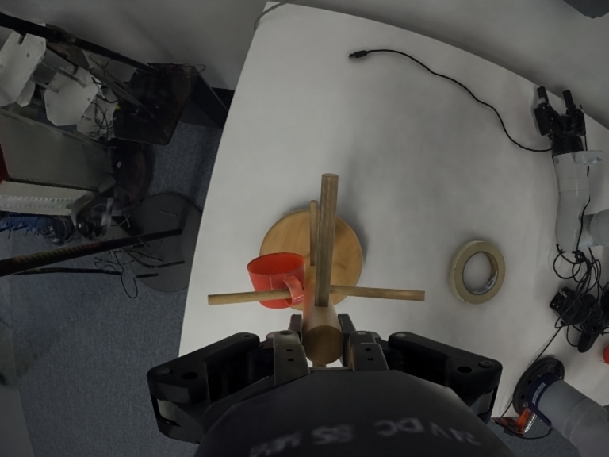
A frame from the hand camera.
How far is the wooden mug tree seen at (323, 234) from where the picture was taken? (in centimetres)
The depth is 16.8 cm.
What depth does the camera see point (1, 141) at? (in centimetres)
The camera is 51.9 cm from point (1, 141).
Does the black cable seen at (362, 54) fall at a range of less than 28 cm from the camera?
nope
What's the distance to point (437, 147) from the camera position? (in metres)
It's about 0.520 m away.
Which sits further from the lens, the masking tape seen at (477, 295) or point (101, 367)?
Point (101, 367) is further.
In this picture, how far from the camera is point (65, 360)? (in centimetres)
It's about 130.2 cm away.
